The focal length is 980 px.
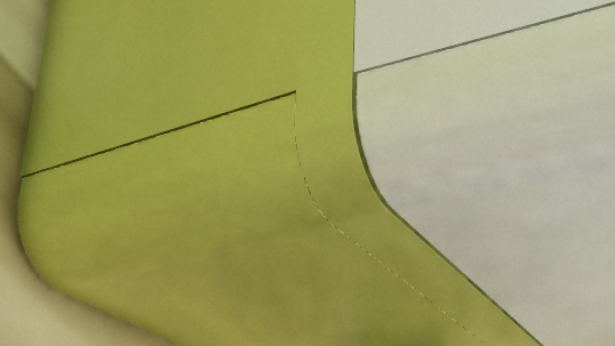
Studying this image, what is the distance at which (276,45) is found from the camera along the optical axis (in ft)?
0.550

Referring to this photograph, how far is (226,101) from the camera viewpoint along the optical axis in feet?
0.551

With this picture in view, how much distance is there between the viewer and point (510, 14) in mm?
146

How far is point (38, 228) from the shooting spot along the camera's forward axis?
18.1 cm

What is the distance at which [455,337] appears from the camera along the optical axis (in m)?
0.213

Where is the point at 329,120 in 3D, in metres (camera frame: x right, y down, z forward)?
(0.004, -0.008, 0.155)

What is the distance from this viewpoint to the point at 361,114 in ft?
0.500

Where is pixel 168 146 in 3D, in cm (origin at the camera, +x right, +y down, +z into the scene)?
(-2.4, -0.4, 17.0)

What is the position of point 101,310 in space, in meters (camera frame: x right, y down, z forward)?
(-0.041, 0.028, 0.198)

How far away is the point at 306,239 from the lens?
16.8 centimetres

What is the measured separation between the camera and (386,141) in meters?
0.150

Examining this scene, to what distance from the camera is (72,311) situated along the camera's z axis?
19.2cm
